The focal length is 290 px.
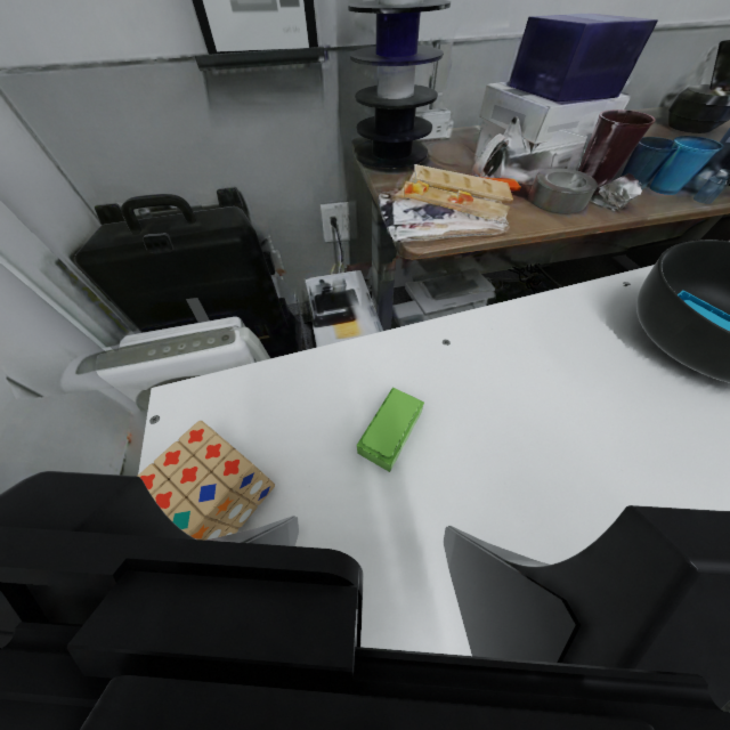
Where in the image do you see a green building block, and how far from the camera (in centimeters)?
[389,434], 23.2 centimeters

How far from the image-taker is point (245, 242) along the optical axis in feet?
2.763

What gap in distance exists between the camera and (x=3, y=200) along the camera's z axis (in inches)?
24.23

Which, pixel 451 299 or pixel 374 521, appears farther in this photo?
pixel 451 299

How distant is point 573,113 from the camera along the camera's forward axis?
0.601m

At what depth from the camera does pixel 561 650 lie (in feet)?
0.199

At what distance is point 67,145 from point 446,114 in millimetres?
1064

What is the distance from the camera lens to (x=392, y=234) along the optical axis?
554mm

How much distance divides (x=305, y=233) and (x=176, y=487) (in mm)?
1132

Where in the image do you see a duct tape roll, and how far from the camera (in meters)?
[559,183], 0.646 meters

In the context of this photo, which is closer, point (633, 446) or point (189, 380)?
point (633, 446)

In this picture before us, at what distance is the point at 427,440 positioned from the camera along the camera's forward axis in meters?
0.253

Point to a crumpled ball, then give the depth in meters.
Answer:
[624, 189], 0.584 meters

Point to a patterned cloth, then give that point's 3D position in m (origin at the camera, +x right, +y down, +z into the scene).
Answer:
(444,222), at (0.154, -0.276, 0.564)

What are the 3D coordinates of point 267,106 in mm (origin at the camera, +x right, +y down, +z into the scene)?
(-277, -734, 825)

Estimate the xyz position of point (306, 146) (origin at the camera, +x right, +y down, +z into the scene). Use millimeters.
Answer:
(-186, -691, 917)

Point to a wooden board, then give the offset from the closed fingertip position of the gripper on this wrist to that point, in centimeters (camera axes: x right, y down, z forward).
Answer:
[468, 203], offset (20.4, -40.6, 43.4)

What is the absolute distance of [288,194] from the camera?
1.016 meters

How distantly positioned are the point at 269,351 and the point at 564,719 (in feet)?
3.751

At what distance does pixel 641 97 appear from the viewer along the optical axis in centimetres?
100.4

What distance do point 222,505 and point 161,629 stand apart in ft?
0.577

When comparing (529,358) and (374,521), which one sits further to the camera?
(529,358)
